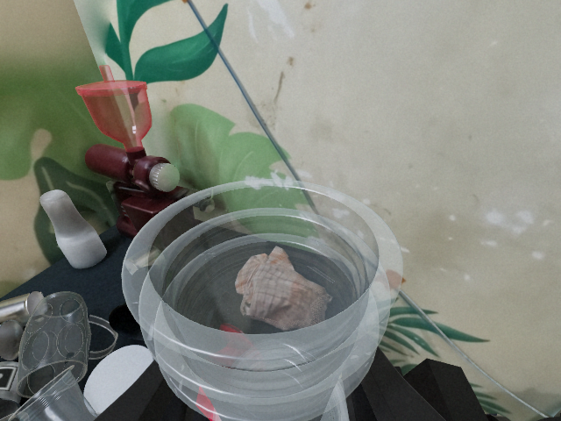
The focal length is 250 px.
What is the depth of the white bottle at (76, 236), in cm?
51.0
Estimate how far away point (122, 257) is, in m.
0.550
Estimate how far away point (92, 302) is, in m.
0.455
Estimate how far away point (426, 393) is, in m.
0.131
